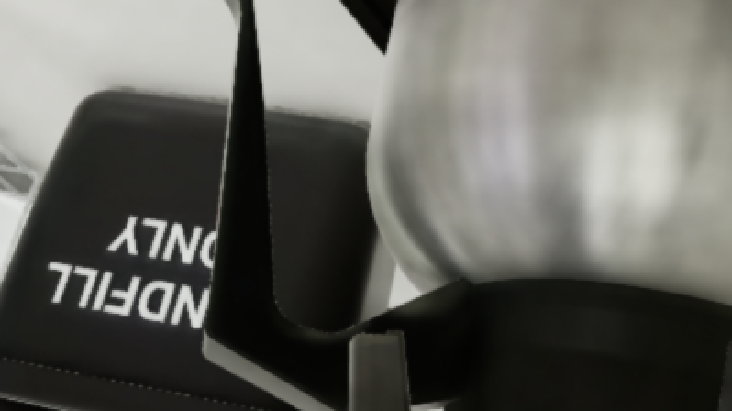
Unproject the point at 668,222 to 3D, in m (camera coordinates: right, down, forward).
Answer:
(0.070, 0.004, 0.265)

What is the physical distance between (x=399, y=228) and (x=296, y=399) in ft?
0.180

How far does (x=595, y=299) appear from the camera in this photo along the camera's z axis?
280 millimetres

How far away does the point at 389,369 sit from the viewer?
0.496 feet

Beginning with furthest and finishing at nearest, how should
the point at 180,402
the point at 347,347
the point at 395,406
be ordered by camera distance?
the point at 180,402 → the point at 347,347 → the point at 395,406

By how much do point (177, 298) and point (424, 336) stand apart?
225 mm

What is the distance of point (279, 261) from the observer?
1.651 feet

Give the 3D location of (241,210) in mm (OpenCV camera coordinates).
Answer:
(-33, 1, 302)

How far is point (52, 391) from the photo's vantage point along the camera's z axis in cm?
48.9

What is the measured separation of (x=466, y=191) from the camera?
0.941ft

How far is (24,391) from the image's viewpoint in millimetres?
491

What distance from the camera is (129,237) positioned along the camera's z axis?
520 mm

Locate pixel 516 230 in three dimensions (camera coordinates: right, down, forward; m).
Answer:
(0.037, 0.006, 0.282)

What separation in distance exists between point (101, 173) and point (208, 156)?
52 mm

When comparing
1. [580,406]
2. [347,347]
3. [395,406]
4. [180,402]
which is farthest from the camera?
[180,402]

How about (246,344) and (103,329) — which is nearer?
(246,344)

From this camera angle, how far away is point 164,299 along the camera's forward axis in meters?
0.504

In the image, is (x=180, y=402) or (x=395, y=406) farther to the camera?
(x=180, y=402)

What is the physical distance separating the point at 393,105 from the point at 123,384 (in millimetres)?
230

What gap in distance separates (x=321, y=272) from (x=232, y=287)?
0.206 meters

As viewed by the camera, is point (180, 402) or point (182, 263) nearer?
point (180, 402)

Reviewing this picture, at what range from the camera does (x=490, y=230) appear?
287 millimetres
